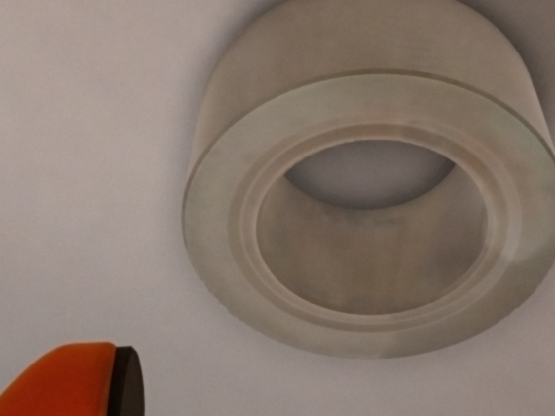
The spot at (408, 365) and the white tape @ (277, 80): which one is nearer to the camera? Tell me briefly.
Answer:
The white tape @ (277, 80), by the look of it.
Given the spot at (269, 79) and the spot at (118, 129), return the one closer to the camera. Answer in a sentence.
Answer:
The closer one is the spot at (269, 79).
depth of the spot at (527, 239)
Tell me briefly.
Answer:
Around 4.2 inches.
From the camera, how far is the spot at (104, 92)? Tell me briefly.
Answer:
About 4.7 inches.
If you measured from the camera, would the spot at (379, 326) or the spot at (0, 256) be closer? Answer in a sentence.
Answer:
Pretty sure it's the spot at (379, 326).
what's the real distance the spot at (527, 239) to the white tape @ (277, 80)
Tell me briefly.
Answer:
About 1.3 inches, straight-line.
